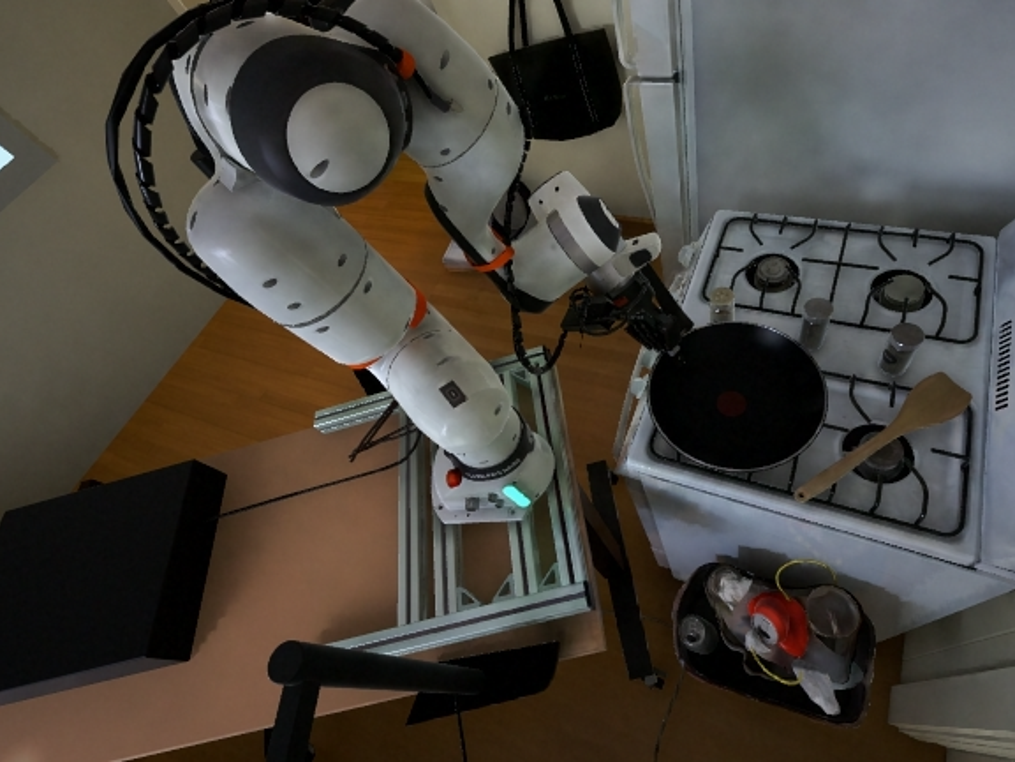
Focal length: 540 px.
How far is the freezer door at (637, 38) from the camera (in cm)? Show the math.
Real span: about 11.4 cm
Edges: (617, 40), (676, 36)
Span in pixels = sqrt((676 - 617)^2 + (40 - 36)^2) = 59 px
Distance = focal length * real span / span in pixels = 540 * 11.4 / 59 = 104.3 cm
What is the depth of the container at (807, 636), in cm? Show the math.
Real span: about 25.1 cm
Edges: (722, 636), (857, 636)
Span in pixels = 857 - 722 = 135 px
Distance = focal length * real span / span in pixels = 540 * 25.1 / 135 = 100.4 cm
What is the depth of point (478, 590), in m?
0.899
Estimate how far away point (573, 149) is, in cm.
229.6
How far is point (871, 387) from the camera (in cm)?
88.9
